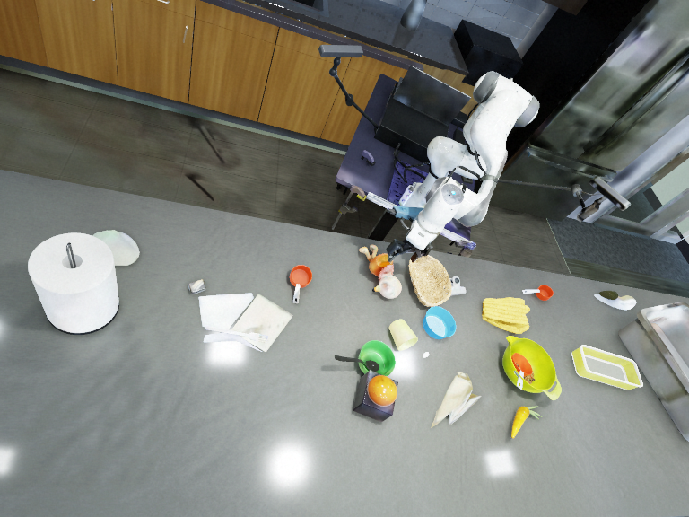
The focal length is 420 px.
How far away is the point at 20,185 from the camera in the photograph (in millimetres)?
1259

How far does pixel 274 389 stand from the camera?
1179 mm

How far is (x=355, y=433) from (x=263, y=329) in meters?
0.402

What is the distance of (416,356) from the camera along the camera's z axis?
1407 millimetres

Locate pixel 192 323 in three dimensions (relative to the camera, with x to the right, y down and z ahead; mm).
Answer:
(-436, 187, 1203)

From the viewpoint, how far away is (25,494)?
87.4cm

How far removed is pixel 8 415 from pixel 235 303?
0.582 meters

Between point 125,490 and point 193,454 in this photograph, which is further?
point 193,454

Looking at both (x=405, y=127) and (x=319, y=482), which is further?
(x=405, y=127)

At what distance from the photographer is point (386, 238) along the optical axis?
2.993 metres

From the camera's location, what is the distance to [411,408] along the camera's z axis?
129.2 centimetres

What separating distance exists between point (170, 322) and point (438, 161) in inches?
43.98

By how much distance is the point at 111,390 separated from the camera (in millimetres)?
1036

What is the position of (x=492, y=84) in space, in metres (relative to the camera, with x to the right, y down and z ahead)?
(0.461, -0.542, 1.311)

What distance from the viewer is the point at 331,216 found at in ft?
9.593

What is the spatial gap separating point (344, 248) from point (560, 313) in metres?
0.984

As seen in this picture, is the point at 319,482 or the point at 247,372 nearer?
the point at 319,482
